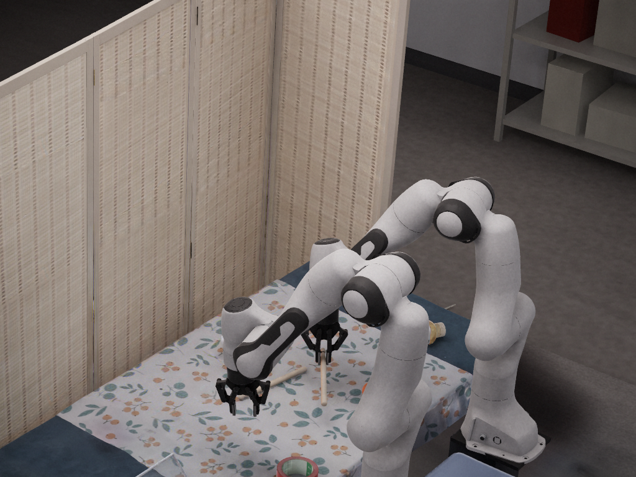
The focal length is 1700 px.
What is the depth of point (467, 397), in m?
4.697
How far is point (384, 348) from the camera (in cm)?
379.5
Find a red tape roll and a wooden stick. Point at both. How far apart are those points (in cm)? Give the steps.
Red tape roll: pixel (309, 470), depth ≈ 424.0 cm
Wooden stick: pixel (323, 382), depth ≈ 446.9 cm
Gap across the image ≈ 20.2 cm
Depth gap = 446.9 − 424.0 = 22.9 cm
Straight-line distance = √(gap across the image² + depth gap²) = √(20.2² + 22.9²) = 30.5 cm
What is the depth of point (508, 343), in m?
4.217
